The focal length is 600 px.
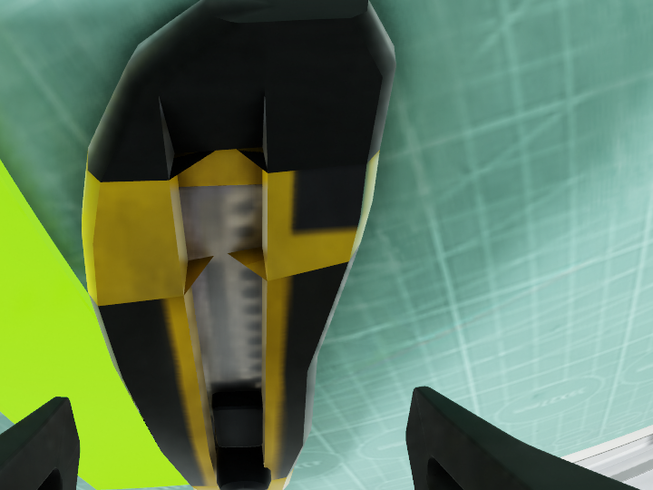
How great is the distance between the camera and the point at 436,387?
0.169 metres

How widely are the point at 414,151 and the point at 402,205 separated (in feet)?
0.043

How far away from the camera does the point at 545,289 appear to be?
0.140 meters

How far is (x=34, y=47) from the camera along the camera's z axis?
3.07 inches

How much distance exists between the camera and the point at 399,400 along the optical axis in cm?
17.2

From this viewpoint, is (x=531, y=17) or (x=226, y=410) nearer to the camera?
(x=531, y=17)

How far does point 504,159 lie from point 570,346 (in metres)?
0.081

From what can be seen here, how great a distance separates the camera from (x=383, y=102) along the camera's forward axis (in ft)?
0.234

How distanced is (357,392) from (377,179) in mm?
79

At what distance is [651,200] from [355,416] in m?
0.104

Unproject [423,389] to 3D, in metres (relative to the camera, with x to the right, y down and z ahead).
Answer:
(0.019, 0.028, 0.113)

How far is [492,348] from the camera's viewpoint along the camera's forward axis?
157 mm

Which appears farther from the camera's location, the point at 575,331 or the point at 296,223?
the point at 575,331

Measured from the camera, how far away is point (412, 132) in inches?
3.93

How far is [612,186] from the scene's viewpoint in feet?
0.380

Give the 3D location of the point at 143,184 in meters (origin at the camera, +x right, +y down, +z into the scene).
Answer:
(-0.023, -0.008, 0.074)

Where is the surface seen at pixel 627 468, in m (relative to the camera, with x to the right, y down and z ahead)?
(0.172, 0.126, 0.297)

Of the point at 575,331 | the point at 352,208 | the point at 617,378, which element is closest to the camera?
the point at 352,208

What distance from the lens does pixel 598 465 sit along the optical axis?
301 millimetres

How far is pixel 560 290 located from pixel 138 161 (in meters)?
0.109

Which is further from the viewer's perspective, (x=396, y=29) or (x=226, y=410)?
(x=226, y=410)

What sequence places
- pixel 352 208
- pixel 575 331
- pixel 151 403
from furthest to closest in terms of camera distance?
pixel 575 331 > pixel 151 403 > pixel 352 208
